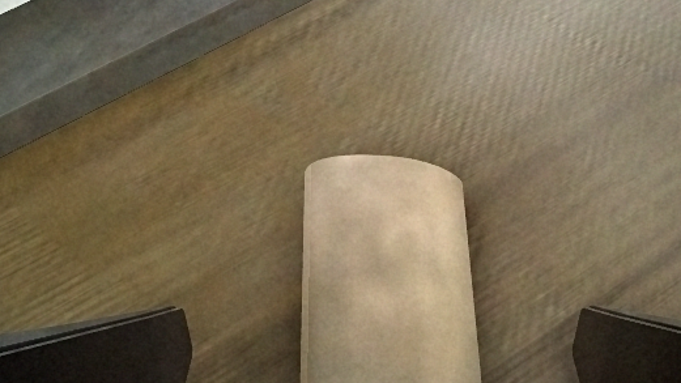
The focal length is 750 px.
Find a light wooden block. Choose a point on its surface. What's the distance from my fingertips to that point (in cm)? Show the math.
Where the fingertips would meet: pixel (382, 327), depth ≈ 13.0 cm
Light wooden block: pixel (384, 228), depth ≈ 13.3 cm
Forward = object depth - fingertip depth = 13.3 - 13.0 = 0.3 cm
Right of the fingertips ≈ 0.0 cm
Down from the fingertips ≈ -1.7 cm
Distance = sqrt(forward^2 + right^2 + down^2) = sqrt(0.3^2 + 0.0^2 + (-1.7)^2) = 1.7 cm
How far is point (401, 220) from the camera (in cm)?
13.4
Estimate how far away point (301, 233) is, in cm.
16.7
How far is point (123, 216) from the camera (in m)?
0.17
